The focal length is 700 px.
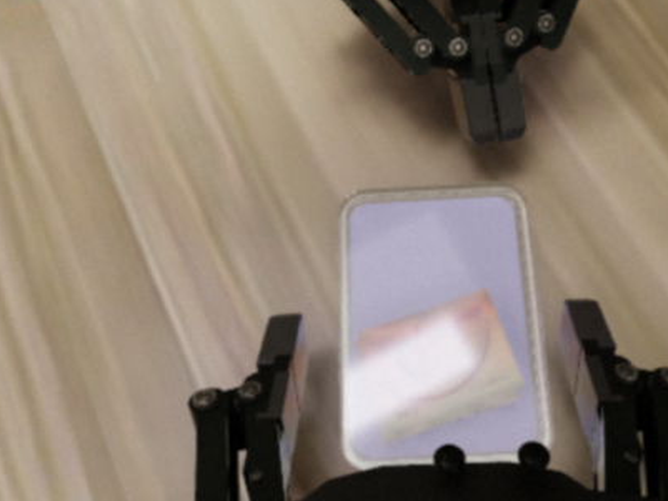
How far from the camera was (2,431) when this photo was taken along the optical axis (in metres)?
0.223

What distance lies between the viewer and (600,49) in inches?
9.20

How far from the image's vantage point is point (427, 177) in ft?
0.749

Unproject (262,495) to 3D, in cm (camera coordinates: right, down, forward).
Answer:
(-1.3, 4.6, 13.8)

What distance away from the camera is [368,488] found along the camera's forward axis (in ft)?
0.432

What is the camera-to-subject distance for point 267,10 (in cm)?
25.6

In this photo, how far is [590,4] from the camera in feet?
0.785

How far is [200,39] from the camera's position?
0.256 m

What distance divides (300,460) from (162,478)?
0.131ft

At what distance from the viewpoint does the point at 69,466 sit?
21.7 cm

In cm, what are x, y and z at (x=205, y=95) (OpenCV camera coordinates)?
(-4.4, -5.5, 24.8)

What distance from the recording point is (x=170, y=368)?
0.221m

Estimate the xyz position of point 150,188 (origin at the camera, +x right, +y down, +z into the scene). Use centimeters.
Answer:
(-6.0, -2.1, 24.0)

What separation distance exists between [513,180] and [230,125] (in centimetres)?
9.8
